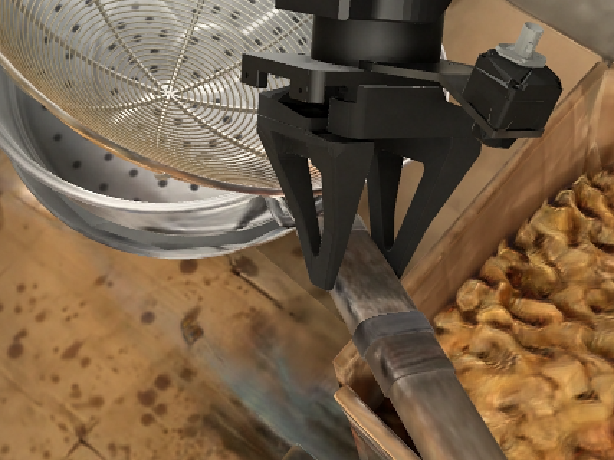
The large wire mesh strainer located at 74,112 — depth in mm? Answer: 605
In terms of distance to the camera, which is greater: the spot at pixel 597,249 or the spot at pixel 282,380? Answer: spot at pixel 282,380
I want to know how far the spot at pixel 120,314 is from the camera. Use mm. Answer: 1204
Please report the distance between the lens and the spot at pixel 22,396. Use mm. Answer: 1185
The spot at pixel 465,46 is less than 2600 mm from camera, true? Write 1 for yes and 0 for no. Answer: 1
